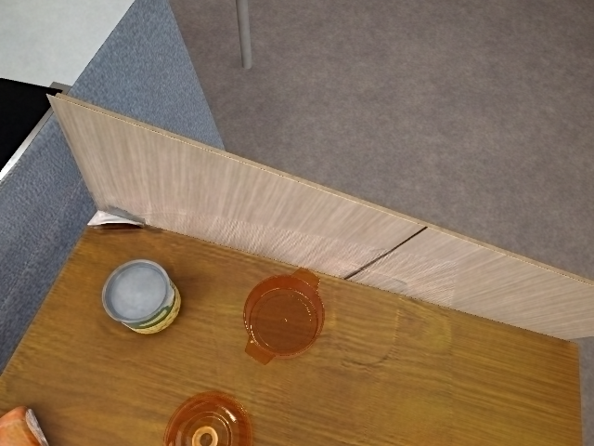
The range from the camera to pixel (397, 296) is 471 mm.
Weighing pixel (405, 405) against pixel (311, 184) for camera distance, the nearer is pixel (311, 184).
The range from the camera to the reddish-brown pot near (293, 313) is 454 mm.
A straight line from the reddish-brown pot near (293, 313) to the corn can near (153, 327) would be 151 mm long.
